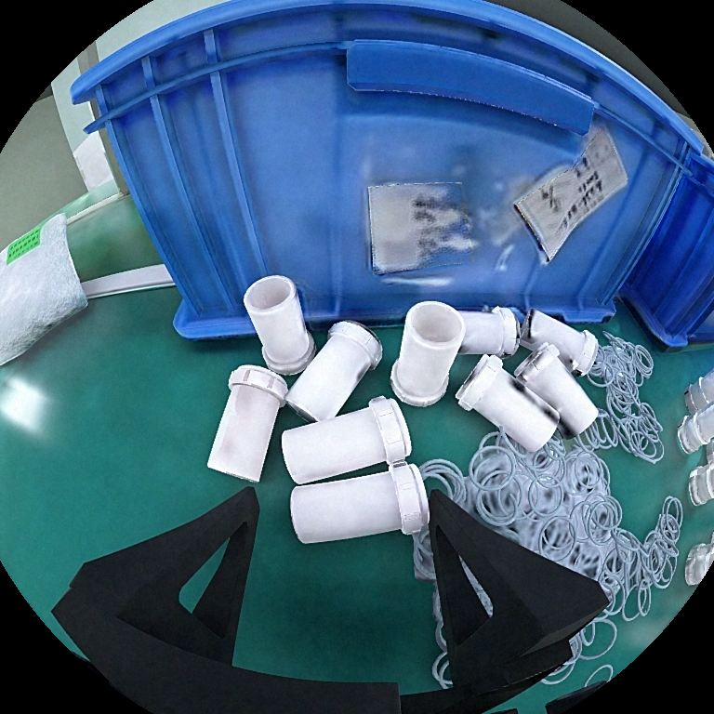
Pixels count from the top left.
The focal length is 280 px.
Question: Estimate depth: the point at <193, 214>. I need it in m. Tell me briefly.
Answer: Approximately 0.104 m.

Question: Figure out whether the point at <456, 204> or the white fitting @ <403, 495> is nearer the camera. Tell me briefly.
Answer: The white fitting @ <403, 495> sits closer.

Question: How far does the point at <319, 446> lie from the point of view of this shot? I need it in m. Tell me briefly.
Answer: That's 0.107 m.

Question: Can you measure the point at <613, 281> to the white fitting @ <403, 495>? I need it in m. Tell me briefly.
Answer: 0.213 m

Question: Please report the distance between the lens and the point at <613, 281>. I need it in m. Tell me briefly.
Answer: Roughly 0.146 m from the viewpoint.

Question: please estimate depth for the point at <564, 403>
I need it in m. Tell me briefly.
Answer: Maybe 0.116 m.

